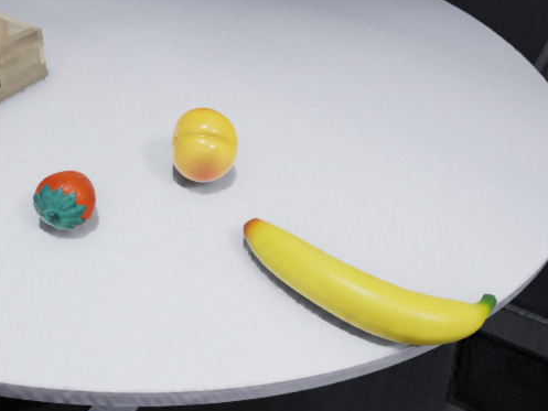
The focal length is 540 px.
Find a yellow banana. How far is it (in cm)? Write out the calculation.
Position in the image: (308, 276)
Endpoints: (257, 257), (477, 329)
Size in the image = √((477 − 257)² + (329 − 257)²) = 231 px
Real size ≈ 15.1 cm
Depth = focal length × real size ÷ size in the image = 540 × 15.1 ÷ 231 = 35.3 cm
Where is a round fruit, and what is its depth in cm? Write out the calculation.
Position in the image: (216, 141)
Endpoints: (204, 107), (204, 181)
Size in the image = 181 − 107 = 74 px
Real size ≈ 6.0 cm
Depth = focal length × real size ÷ size in the image = 540 × 6.0 ÷ 74 = 43.8 cm
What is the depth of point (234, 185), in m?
0.473
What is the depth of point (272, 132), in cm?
54.2
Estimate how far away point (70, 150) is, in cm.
48.5
